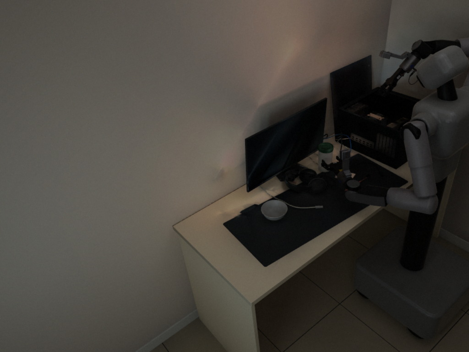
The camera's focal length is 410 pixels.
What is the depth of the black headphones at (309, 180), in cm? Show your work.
True size ≈ 22.2 cm
Opposite edges: (283, 176), (326, 183)
Size in pixels = √((326 − 283)² + (183 − 176)²) = 44 px
Distance from the camera = focal length × true size / size in pixels = 410 × 22.2 / 44 = 206.9 cm
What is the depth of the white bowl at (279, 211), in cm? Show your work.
True size ≈ 12.5 cm
Opposite edges: (261, 210), (287, 210)
Size in pixels = 287 − 261 = 26 px
Distance from the camera = focal length × true size / size in pixels = 410 × 12.5 / 26 = 197.1 cm
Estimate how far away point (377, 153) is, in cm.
223.0
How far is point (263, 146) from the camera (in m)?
1.983
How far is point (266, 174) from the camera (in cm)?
209.8
